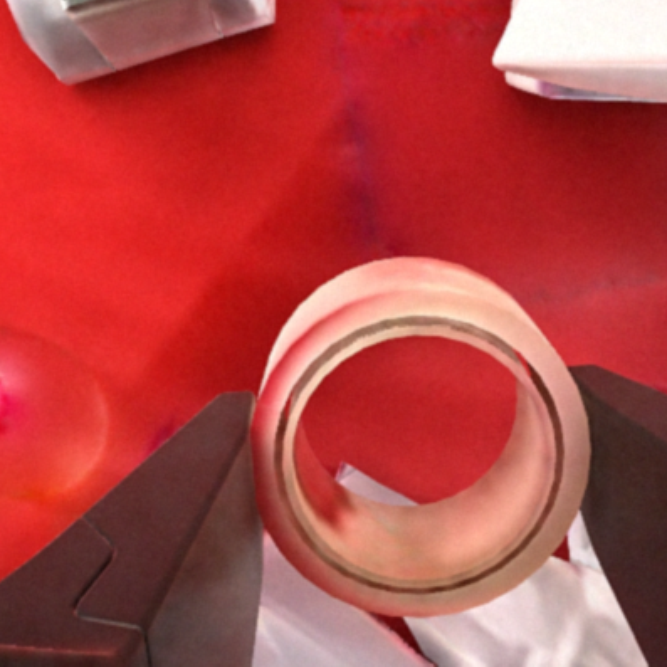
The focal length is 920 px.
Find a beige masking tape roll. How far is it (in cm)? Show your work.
Pixel: (304, 503)
Opposite edges: (379, 612), (465, 267)
Apparent size = sqrt((465 - 379)**2 + (612 - 267)**2) = 356 px
Real size ~ 3.9 cm
Distance from the camera = focal length * real size / apparent size = 920 * 3.9 / 356 = 10.1 cm
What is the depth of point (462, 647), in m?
0.199
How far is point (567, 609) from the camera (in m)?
0.202
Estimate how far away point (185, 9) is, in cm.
17.7
